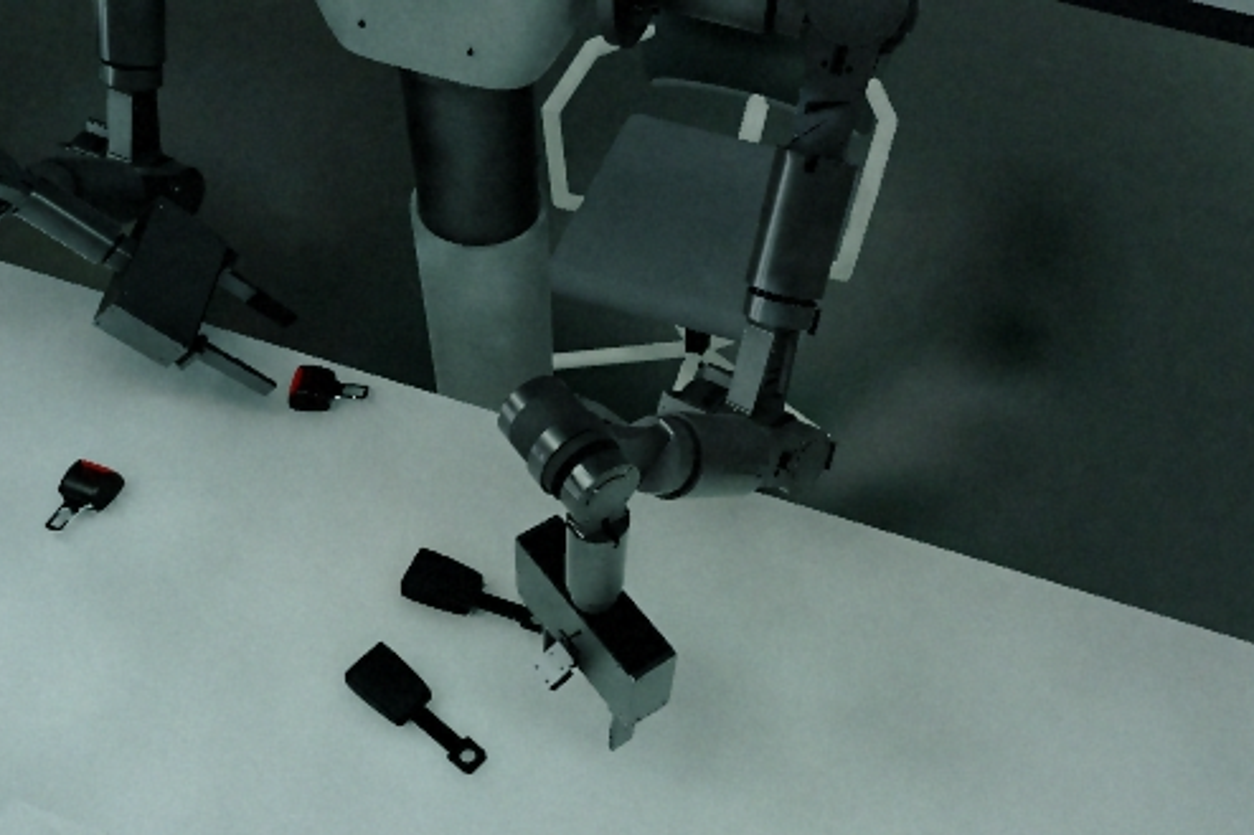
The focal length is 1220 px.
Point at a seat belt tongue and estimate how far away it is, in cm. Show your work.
Position in the image: (318, 394)
Opposite edges: (289, 388), (369, 388)
Apparent size = 369 - 289 = 80 px
Physical size ≈ 8.8 cm
Depth = focal length × physical size / apparent size = 1220 × 8.8 / 80 = 134.2 cm
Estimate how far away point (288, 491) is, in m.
1.32
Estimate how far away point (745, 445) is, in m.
0.99
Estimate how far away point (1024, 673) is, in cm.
125.1
